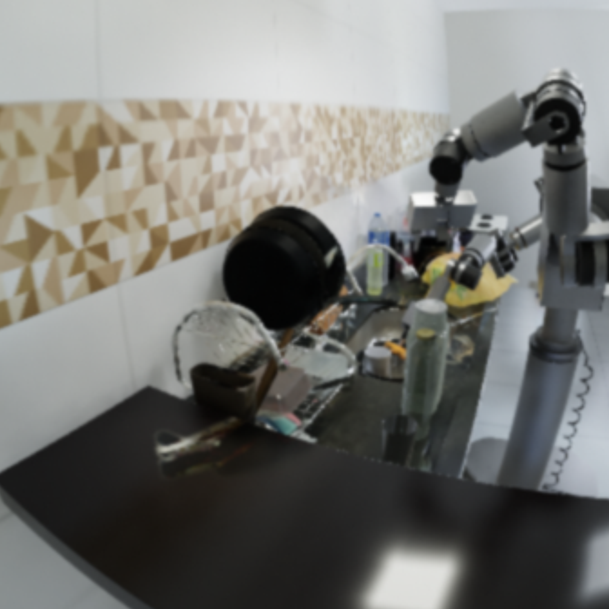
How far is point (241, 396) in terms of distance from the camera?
0.798 m

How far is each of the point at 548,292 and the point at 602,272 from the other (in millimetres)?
348

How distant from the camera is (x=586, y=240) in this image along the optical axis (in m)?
0.705

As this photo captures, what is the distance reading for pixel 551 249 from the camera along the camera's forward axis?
0.964 m

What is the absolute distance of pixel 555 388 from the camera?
46.78 inches

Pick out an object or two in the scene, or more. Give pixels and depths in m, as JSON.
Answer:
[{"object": "glass bottle", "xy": [421, 399], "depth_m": 0.979}, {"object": "black frying pan", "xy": [294, 214], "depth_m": 1.009}]

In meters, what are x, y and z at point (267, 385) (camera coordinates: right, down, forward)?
(-0.067, 0.152, 0.858)

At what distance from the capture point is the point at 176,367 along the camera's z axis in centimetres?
93.2

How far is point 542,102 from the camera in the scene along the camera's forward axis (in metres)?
0.540

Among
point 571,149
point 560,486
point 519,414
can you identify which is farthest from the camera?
point 560,486

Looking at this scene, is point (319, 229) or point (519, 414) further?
point (519, 414)

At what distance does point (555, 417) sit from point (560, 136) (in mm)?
961

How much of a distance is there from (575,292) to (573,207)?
43.8cm

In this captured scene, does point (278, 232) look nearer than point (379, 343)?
Yes

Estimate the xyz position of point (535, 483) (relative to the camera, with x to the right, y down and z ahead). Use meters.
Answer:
(0.760, 0.610, 1.328)

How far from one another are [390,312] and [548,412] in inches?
29.79

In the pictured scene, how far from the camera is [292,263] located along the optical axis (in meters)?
0.931

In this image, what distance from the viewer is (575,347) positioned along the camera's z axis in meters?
1.162
